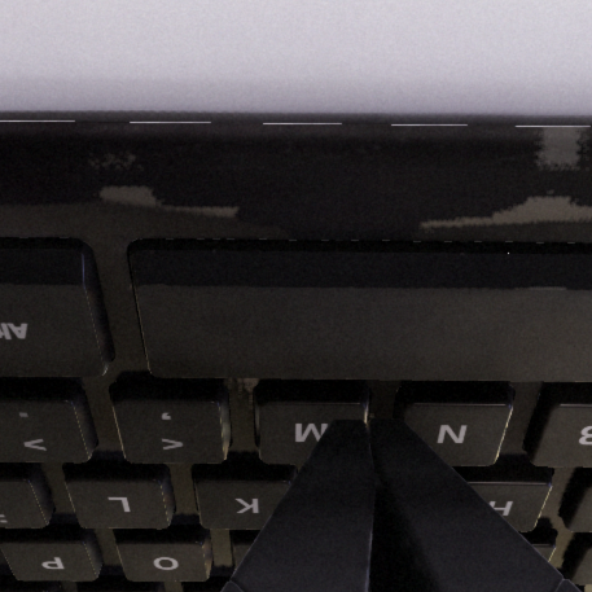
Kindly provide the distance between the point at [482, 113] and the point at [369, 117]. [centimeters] Approx. 1.2 centimeters
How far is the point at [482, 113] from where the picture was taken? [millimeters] Approx. 100 millimeters
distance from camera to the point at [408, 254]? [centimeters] Approx. 9.9 centimeters
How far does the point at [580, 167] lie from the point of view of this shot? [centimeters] Approx. 9.4 centimeters
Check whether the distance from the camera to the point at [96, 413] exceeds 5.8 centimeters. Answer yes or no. Yes
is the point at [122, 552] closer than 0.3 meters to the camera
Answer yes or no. Yes
